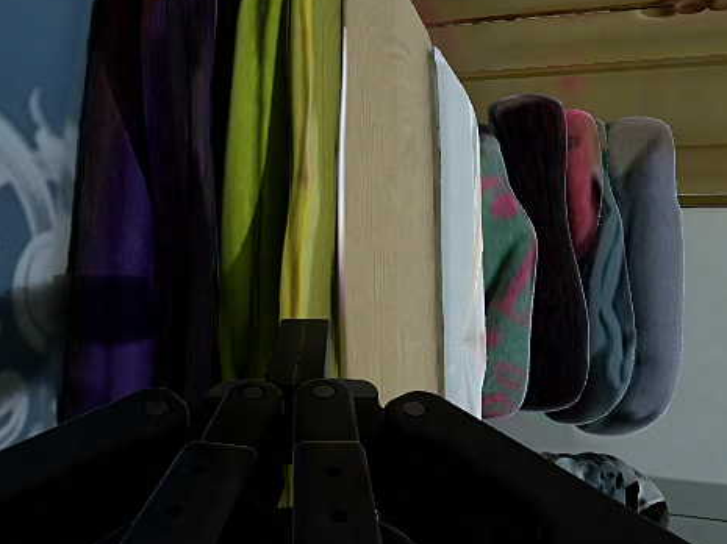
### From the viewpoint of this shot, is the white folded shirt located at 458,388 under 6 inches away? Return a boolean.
false

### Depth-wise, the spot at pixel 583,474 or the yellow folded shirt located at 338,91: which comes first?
The yellow folded shirt located at 338,91, it seems.

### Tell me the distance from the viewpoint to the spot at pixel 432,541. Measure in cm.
Depth: 11.2 centimeters.

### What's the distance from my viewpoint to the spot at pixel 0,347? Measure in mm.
It's about 195 millimeters away.

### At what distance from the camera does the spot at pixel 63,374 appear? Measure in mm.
Estimated at 225 millimeters.

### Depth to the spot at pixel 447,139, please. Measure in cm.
It's about 32.3 centimeters away.

